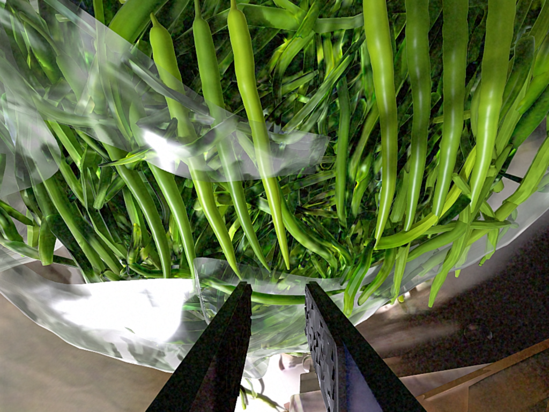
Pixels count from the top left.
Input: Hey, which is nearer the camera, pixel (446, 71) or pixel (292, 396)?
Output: pixel (446, 71)
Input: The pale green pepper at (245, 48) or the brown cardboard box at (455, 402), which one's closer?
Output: the pale green pepper
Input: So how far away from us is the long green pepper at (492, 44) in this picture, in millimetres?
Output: 146mm
